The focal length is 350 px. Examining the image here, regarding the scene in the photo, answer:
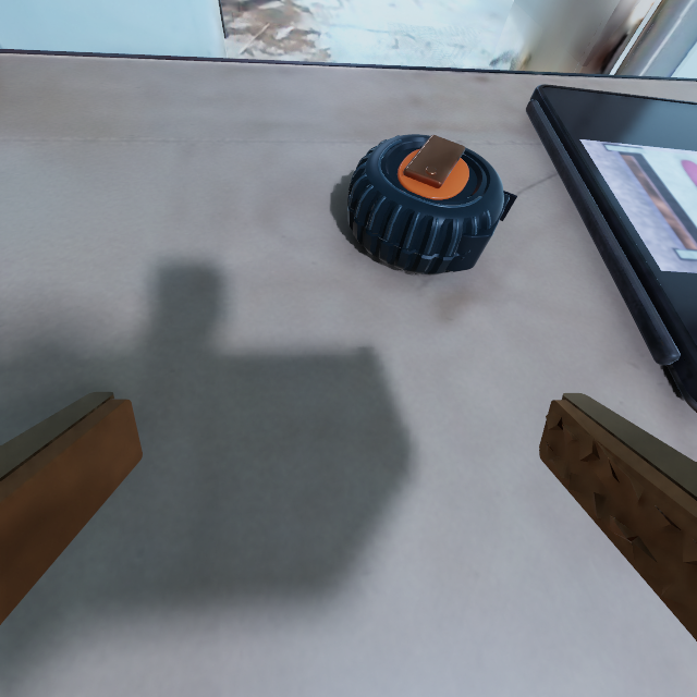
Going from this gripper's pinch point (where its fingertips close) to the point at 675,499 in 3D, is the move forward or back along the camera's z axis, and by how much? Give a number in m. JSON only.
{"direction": "back", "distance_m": 0.024}

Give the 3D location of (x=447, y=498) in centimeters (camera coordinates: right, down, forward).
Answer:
(3.4, 5.2, 12.1)

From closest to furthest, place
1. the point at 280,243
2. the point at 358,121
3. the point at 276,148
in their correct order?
1. the point at 280,243
2. the point at 276,148
3. the point at 358,121

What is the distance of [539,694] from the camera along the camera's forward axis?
3.83 inches

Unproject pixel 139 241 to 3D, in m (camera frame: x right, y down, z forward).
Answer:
(-0.100, -0.051, 0.167)

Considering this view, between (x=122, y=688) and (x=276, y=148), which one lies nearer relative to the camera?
(x=122, y=688)

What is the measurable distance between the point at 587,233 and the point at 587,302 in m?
0.056

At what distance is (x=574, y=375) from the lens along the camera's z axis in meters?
0.152

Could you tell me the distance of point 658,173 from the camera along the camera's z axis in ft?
0.698

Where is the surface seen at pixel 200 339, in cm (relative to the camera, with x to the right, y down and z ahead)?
(-6.1, -0.4, 14.3)

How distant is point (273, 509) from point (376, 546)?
0.035m

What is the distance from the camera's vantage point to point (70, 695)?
8.8 centimetres

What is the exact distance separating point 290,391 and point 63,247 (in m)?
0.128

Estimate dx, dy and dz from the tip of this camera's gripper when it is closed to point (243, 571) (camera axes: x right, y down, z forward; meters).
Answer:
(-0.030, 0.053, 0.042)

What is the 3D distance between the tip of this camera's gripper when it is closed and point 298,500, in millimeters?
67

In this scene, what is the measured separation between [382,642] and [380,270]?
143mm

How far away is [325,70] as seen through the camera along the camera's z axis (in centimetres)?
27.6

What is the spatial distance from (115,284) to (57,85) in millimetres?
184

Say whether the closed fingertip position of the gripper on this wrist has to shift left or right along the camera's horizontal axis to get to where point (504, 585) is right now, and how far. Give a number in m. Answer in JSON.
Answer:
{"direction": "right", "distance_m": 0.051}

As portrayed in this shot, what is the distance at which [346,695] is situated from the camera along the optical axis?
0.306ft

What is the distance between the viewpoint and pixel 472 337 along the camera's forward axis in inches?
6.20

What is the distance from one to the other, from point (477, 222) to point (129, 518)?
16.7 centimetres

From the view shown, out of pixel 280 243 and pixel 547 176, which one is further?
pixel 547 176

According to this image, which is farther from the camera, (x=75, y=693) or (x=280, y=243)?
(x=280, y=243)

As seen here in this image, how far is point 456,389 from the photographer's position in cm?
14.3

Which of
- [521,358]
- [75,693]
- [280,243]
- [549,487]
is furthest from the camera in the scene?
[280,243]

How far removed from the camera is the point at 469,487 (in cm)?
12.4
